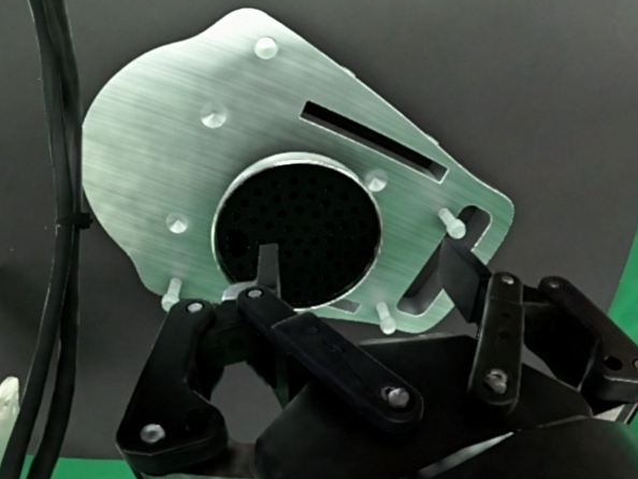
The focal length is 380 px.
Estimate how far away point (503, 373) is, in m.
0.074
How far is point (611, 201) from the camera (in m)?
0.258
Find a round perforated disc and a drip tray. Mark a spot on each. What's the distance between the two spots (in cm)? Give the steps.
Round perforated disc: pixel (319, 249), depth: about 20.0 cm
Drip tray: pixel (262, 163), depth: about 17.5 cm
Offset in the image plane: about 4.9 cm
Depth offset = 20.0 - 17.5 = 2.5 cm
Total distance = sqrt(offset in the image plane^2 + depth offset^2) = sqrt(4.9^2 + 2.5^2) = 5.5 cm
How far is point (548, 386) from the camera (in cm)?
7.5
